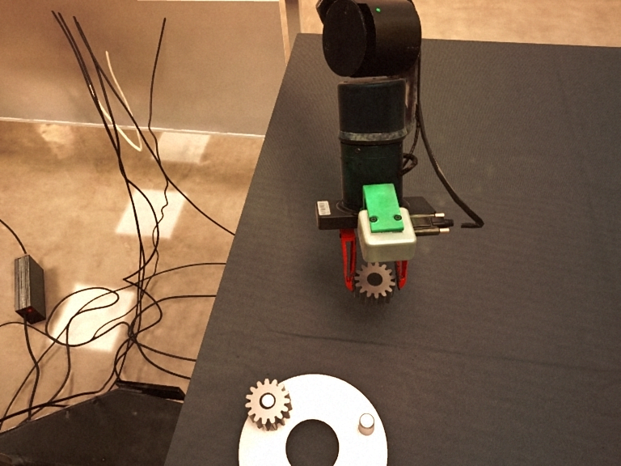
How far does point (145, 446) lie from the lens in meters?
1.020

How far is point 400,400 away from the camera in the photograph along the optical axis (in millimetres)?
478

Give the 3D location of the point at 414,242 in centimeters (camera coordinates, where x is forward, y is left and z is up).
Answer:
(38.3, -8.2, -0.7)

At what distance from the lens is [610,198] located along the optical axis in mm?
608

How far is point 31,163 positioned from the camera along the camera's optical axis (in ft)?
6.558

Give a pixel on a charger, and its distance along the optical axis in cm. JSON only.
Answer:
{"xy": [35, 290], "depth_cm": 155.7}

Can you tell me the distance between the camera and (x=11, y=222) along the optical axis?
1820 mm

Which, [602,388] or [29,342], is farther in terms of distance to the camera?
[29,342]

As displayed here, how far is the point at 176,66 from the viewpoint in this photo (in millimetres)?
1276

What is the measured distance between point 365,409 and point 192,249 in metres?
1.322

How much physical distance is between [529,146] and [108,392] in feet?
3.274

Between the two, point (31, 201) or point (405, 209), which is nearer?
point (405, 209)

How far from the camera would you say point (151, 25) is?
1183 millimetres

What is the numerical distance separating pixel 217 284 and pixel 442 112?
1.083m

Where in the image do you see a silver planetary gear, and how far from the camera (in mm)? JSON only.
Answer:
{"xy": [375, 292], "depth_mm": 480}

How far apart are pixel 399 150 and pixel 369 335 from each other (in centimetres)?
20.4

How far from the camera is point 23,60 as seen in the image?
1341mm

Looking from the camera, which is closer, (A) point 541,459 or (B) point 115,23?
(A) point 541,459

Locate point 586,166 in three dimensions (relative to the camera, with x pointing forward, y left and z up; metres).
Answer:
(0.641, -0.365, 0.088)
